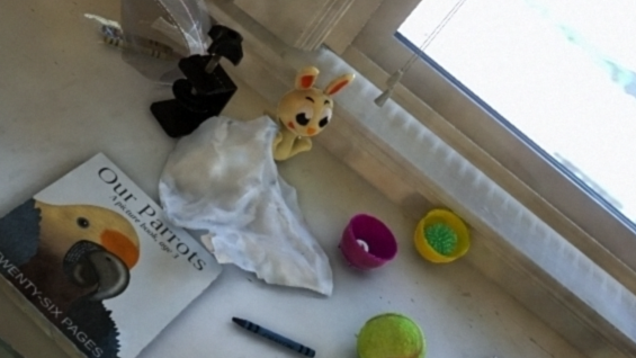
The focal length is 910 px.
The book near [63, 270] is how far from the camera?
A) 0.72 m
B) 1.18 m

A) 0.72 m

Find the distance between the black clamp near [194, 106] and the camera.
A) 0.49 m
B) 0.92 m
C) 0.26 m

B) 0.92 m

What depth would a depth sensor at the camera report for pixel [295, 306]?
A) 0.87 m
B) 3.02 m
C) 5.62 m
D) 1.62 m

A) 0.87 m

